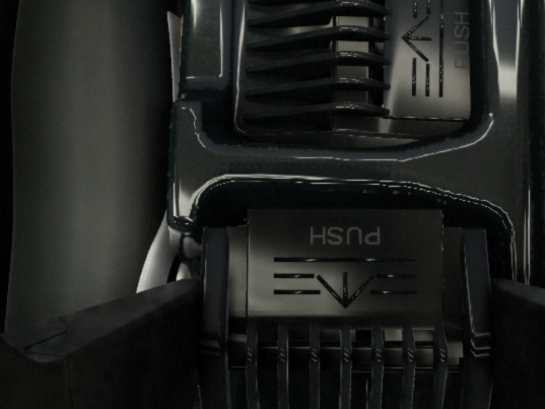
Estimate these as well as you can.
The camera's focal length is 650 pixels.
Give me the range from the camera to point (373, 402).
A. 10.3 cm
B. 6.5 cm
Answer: A.
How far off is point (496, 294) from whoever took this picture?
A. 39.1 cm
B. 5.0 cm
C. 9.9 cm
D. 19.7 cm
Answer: C.
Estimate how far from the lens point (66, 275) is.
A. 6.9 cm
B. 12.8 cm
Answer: B.
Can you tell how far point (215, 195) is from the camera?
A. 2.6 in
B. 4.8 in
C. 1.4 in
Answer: B.
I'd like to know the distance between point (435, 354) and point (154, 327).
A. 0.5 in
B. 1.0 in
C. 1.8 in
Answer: C.
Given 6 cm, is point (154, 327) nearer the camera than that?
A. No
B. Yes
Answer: A.
